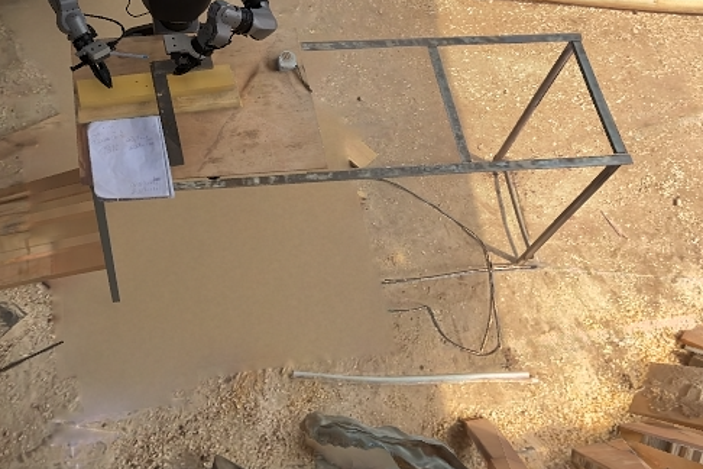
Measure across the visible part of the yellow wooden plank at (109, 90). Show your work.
True size ≈ 18.2 cm
Edges: (78, 94), (153, 86)
Size in pixels = sqrt((153 - 78)^2 + (94 - 86)^2) = 75 px
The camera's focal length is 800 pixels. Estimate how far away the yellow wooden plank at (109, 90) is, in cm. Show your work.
Distance = focal length * true size / size in pixels = 800 * 18.2 / 75 = 194.1 cm
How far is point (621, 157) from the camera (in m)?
2.364
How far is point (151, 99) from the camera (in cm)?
207.5
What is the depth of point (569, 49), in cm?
260.3
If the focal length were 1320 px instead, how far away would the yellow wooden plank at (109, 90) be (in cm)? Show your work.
Distance = focal length * true size / size in pixels = 1320 * 18.2 / 75 = 320.3 cm
